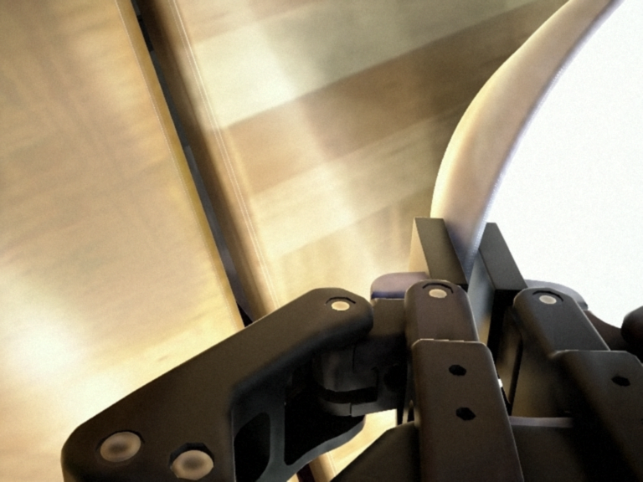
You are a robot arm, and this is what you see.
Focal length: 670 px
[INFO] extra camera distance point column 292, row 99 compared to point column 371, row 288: 8.0 centimetres
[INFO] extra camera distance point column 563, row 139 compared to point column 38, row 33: 7.4 centimetres
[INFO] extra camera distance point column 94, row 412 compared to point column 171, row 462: 14.4 centimetres
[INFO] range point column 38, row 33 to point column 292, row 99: 7.8 centimetres
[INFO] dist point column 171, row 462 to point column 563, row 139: 21.1 centimetres
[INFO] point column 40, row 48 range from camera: 18.0 centimetres
